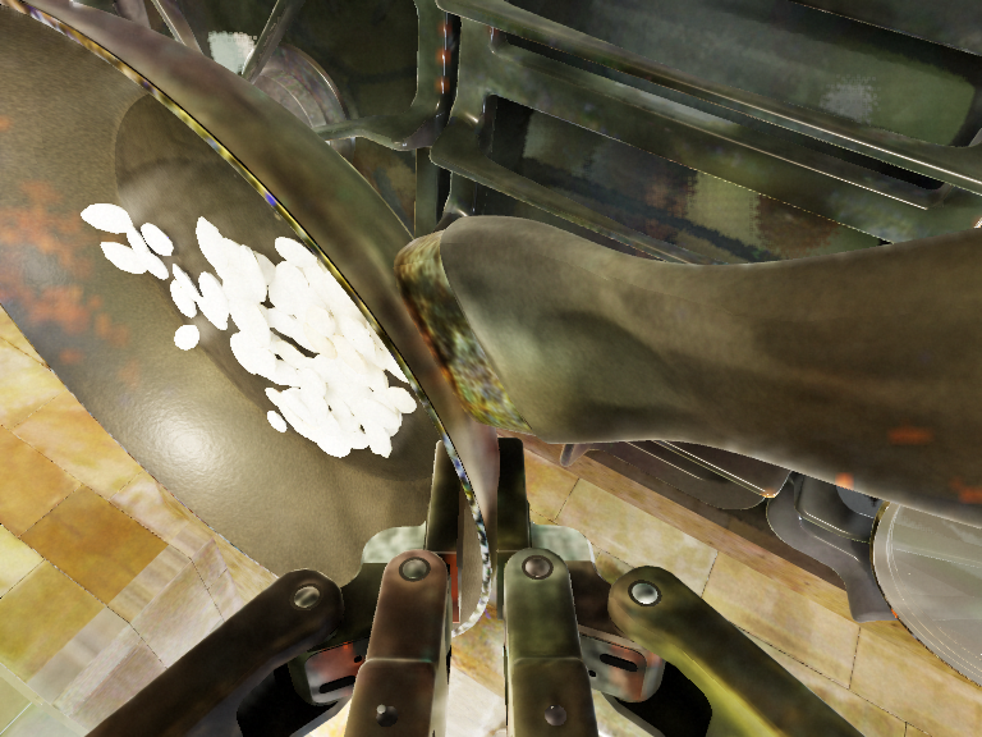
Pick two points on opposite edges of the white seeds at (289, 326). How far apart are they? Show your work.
Real size ≈ 8.5 cm
Edges: (197, 230), (394, 435)
Size in pixels = sqrt((394 - 197)^2 + (435 - 230)^2) = 284 px
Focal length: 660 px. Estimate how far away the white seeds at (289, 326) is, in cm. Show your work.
Distance = focal length * real size / size in pixels = 660 * 8.5 / 284 = 19.8 cm
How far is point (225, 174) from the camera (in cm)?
17.4
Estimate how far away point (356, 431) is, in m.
0.223
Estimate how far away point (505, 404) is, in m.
0.111
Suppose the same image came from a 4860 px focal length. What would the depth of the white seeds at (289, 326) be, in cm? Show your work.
Distance = focal length * real size / size in pixels = 4860 * 8.5 / 284 = 145.5 cm
